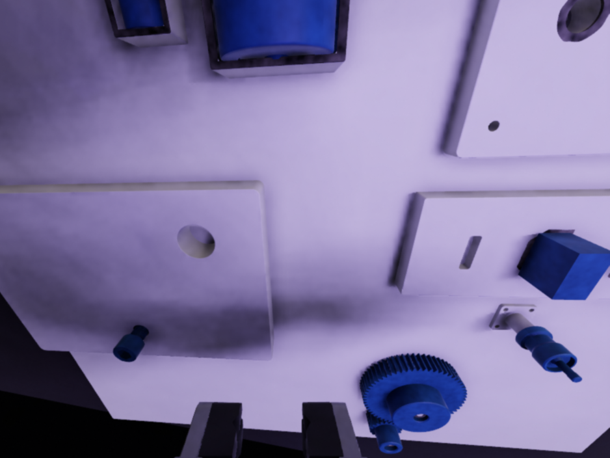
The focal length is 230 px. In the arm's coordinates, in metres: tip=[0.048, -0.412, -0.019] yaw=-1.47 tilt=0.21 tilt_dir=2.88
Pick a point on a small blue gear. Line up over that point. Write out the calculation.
Small blue gear: pixel (385, 430)
Going straight down, the gripper lands at: (281, 300)
Offset right in the picture ≈ 0.073 m
Offset up in the picture ≈ -0.100 m
Picture right, in the arm's axes = (cos(yaw), sin(yaw)) = (cos(-1.47), sin(-1.47)) = (0.101, -0.995)
Picture up, in the arm's axes = (-sin(yaw), cos(yaw)) = (0.995, 0.101)
Move = offset right × picture right + offset up × picture up = 0.073 × (0.101, -0.995) + (-0.100) × (0.995, 0.101) = (-0.092, -0.083) m
New position = tip + move = (0.048, -0.412) + (-0.092, -0.083) = (-0.044, -0.495) m
Length of the move = √((-0.092)² + (-0.083)²) = 0.124 m
Lined up before the move (within 0.02 m)? 0.124 ≥ 0.02, so no
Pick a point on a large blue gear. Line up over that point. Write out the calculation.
Large blue gear: pixel (389, 395)
Going straight down, the gripper lands at: (281, 300)
Offset right in the picture ≈ 0.069 m
Offset up in the picture ≈ -0.064 m
Picture right, in the arm's axes = (cos(yaw), sin(yaw)) = (cos(-1.47), sin(-1.47)) = (0.101, -0.995)
Picture up, in the arm's axes = (-sin(yaw), cos(yaw)) = (0.995, 0.101)
Move = offset right × picture right + offset up × picture up = 0.069 × (0.101, -0.995) + (-0.064) × (0.995, 0.101) = (-0.057, -0.075) m
New position = tip + move = (0.048, -0.412) + (-0.057, -0.075) = (-0.009, -0.487) m
Length of the move = √((-0.057)² + (-0.075)²) = 0.094 m
Lined up before the move (within 0.02 m)? 0.094 ≥ 0.02, so no
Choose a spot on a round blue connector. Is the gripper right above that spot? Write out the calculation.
Round blue connector: pixel (555, 355)
Going straight down, the gripper lands at: (281, 300)
Offset right in the picture ≈ 0.120 m
Offset up in the picture ≈ 0.002 m
Picture right, in the arm's axes = (cos(yaw), sin(yaw)) = (cos(-1.47), sin(-1.47)) = (0.101, -0.995)
Picture up, in the arm's axes = (-sin(yaw), cos(yaw)) = (0.995, 0.101)
Move = offset right × picture right + offset up × picture up = 0.120 × (0.101, -0.995) + 0.002 × (0.995, 0.101) = (0.014, -0.119) m
New position = tip + move = (0.048, -0.412) + (0.014, -0.119) = (0.062, -0.531) m
Length of the move = √(0.014² + (-0.119)²) = 0.120 m
Lined up (within 0.02 m)? 0.120 ≥ 0.02, so no
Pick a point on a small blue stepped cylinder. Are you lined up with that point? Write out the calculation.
Small blue stepped cylinder: pixel (135, 341)
Going straight down, the gripper lands at: (281, 300)
Offset right in the picture ≈ -0.077 m
Offset up in the picture ≈ -0.011 m
Picture right, in the arm's axes = (cos(yaw), sin(yaw)) = (cos(-1.47), sin(-1.47)) = (0.101, -0.995)
Picture up, in the arm's axes = (-sin(yaw), cos(yaw)) = (0.995, 0.101)
Move = offset right × picture right + offset up × picture up = -0.077 × (0.101, -0.995) + (-0.011) × (0.995, 0.101) = (-0.019, 0.076) m
New position = tip + move = (0.048, -0.412) + (-0.019, 0.076) = (0.029, -0.336) m
Length of the move = √((-0.019)² + 0.076²) = 0.078 m
Lined up (within 0.02 m)? 0.078 ≥ 0.02, so no
